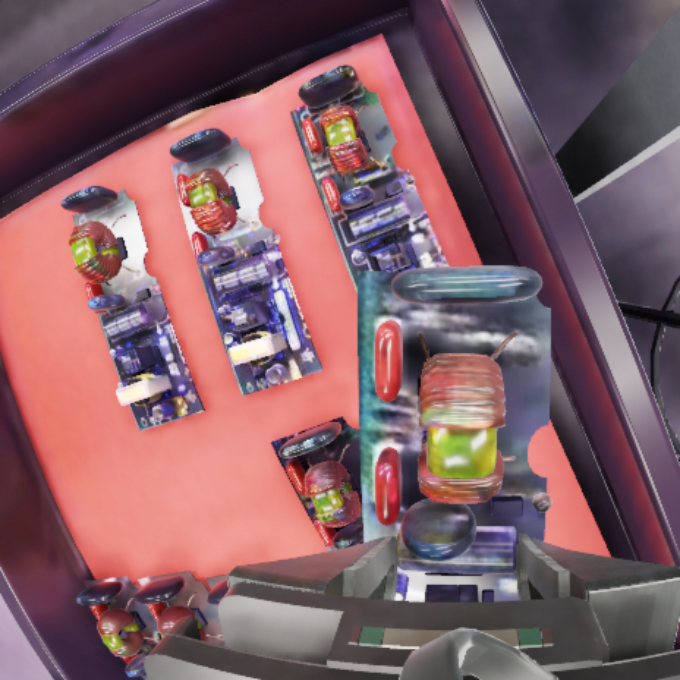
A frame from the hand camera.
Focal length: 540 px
Input: Of the spot at x=396, y=387 and the circuit board at x=245, y=263, which sits deeper in the scene?
Output: circuit board at x=245, y=263
Input: For this image, determine the depth of the spot at x=16, y=367. Use cm. Roughly is fine.
Output: 42
Input: Estimate the true distance between the circuit board at x=245, y=263 and the spot at x=387, y=163. Use cm. Roughly is fine.
Output: 11
Input: What's the distance to the spot at x=387, y=163 from the camera position? Use cm. Roughly is fine.
Output: 34
Input: Which of the spot at x=562, y=191 and the spot at x=3, y=333 is the camera farther from?
Output: spot at x=3, y=333
